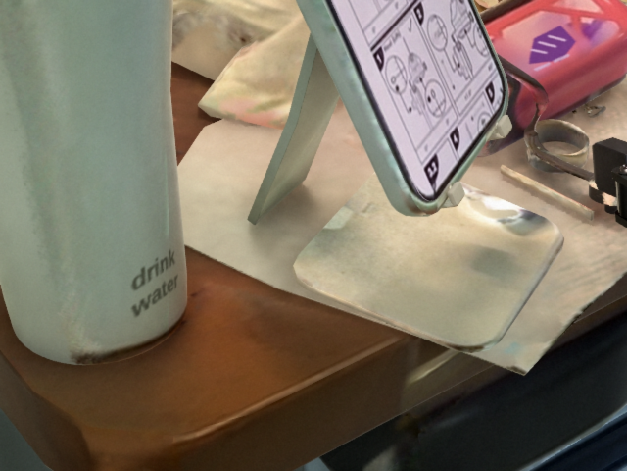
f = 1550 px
[request] Depth order question: does the thin beige stick @ x=509, y=174 come after point x=435, y=158 going away from the camera?
A. Yes
B. No
[reply] A. Yes
[request] Along the viewing direction, how far away is the phone stand @ x=382, y=256?
A. 356 mm
B. 842 mm
C. 1295 mm
D. 548 mm
[reply] D. 548 mm
[request] Quick one: depth of point x=441, y=62?
A. 827 mm
B. 2184 mm
C. 509 mm
D. 1344 mm
[reply] C. 509 mm
[request] From the camera's point of view, which is nearer: the wide ring @ x=555, y=127 or point x=514, y=345?
A. point x=514, y=345
B. the wide ring @ x=555, y=127
[reply] A. point x=514, y=345
[request] which is nearer, point x=361, y=174 or point x=409, y=108
A. point x=361, y=174
B. point x=409, y=108
[reply] B. point x=409, y=108
